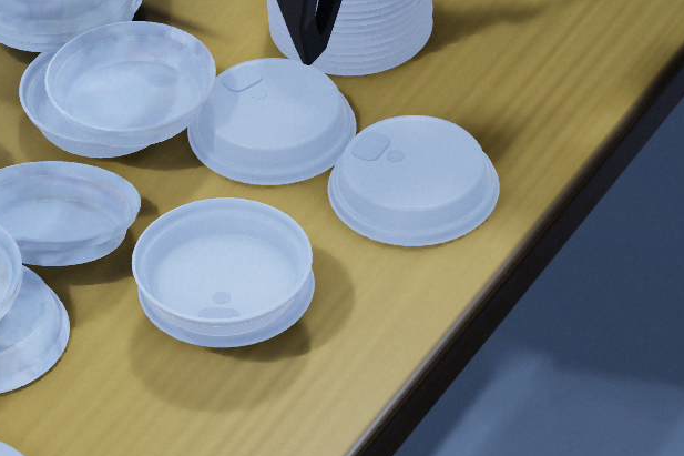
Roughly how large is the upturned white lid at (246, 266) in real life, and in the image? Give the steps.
True size ≈ 8.4 cm
Edges: (131, 266), (311, 266)
Apparent size = 311 - 131 = 180 px
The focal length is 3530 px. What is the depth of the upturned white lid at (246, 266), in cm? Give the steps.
Distance from the camera = focal length × true size / apparent size = 3530 × 8.4 / 180 = 164.7 cm
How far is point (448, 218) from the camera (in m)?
1.71
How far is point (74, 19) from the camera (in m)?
1.78
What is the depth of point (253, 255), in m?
1.68
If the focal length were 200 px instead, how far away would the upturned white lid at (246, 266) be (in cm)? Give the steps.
Distance from the camera = focal length × true size / apparent size = 200 × 8.4 / 180 = 9.3 cm
